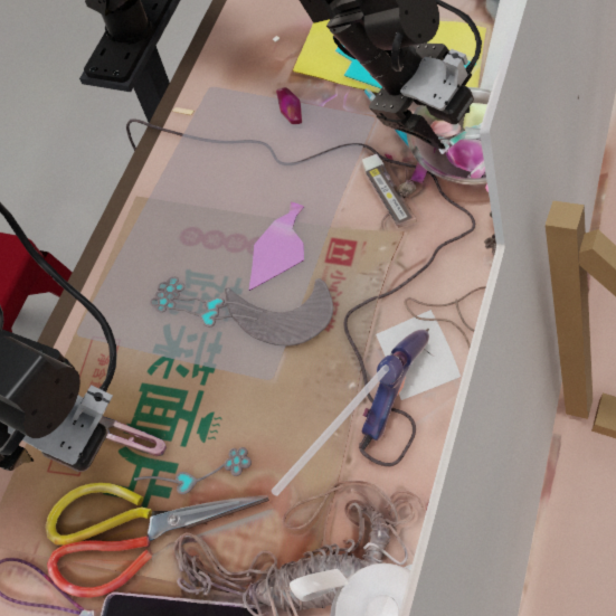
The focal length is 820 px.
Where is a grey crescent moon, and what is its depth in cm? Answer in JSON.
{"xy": [274, 327], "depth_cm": 99.5}
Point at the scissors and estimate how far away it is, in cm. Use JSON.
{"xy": [230, 505], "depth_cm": 88.4}
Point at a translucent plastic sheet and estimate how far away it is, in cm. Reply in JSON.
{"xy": [227, 197], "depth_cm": 110.6}
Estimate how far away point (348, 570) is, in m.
0.82
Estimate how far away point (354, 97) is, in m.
1.20
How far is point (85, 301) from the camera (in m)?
0.72
